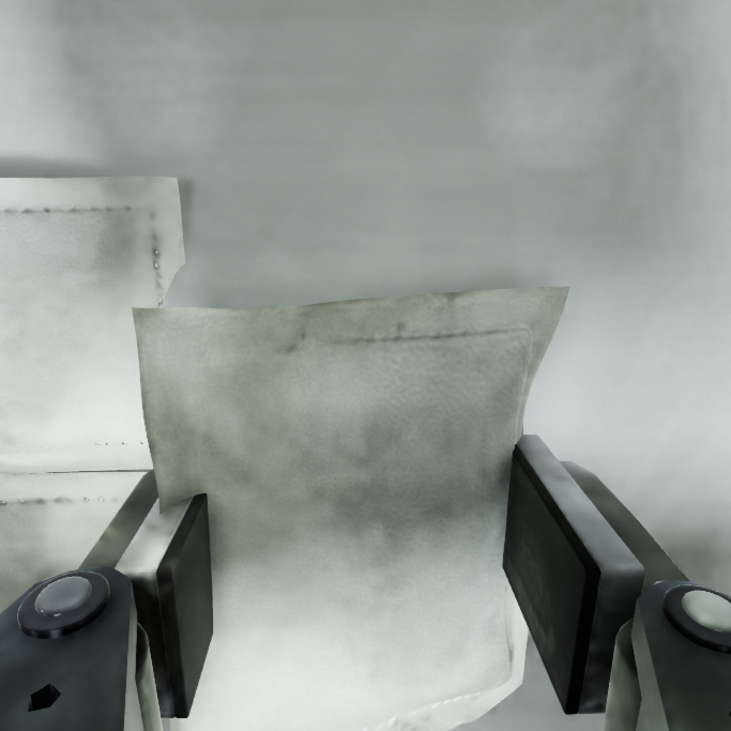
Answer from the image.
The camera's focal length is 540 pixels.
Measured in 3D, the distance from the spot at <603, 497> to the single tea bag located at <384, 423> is 0.035 metres.
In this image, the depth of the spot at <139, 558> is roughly 0.061 metres.
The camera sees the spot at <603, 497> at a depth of 0.082 metres.
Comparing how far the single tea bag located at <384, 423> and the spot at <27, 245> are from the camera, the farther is the spot at <27, 245>.
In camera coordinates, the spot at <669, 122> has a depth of 0.111 metres.
